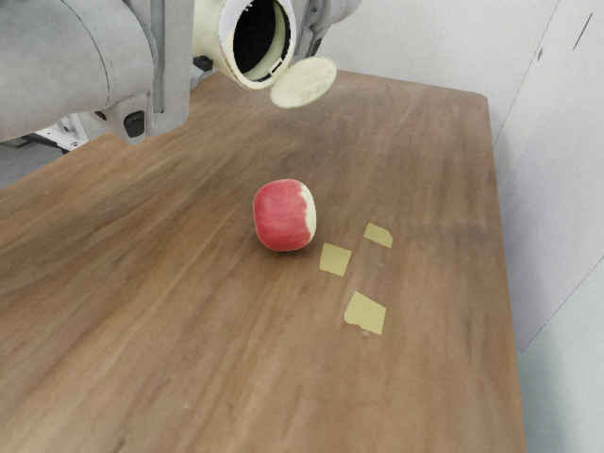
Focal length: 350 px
Give me the range from the camera to the apple located at x=276, y=211. Give it in cm. 32.9 cm.
Is it more than 10 cm from the camera to the spot at x=204, y=281? Yes.
depth of the spot at x=505, y=34 relative to the spot at x=18, y=214, how much more
Give it in cm. 34.4 cm.
Find the depth of the spot at x=21, y=400. Give it in cm. 24.7 cm.
Quick one: the spot at x=471, y=208 or the spot at x=209, y=247, which is farther out from the camera? The spot at x=471, y=208.
